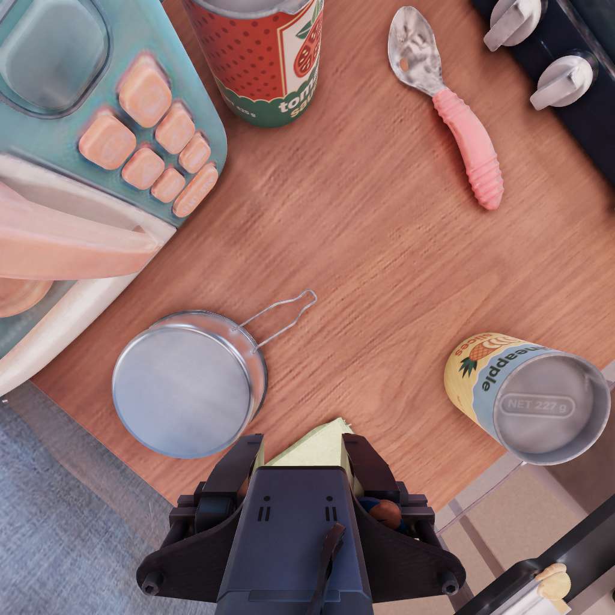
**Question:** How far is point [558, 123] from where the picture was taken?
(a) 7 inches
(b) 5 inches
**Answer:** a

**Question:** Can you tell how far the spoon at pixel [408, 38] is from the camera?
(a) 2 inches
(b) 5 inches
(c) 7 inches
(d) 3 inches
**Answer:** c

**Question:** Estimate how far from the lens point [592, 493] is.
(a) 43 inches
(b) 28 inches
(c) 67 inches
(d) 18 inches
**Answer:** d

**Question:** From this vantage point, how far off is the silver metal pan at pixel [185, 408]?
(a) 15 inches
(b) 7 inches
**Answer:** b

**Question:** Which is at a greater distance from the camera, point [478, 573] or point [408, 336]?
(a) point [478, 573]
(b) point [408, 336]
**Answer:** a

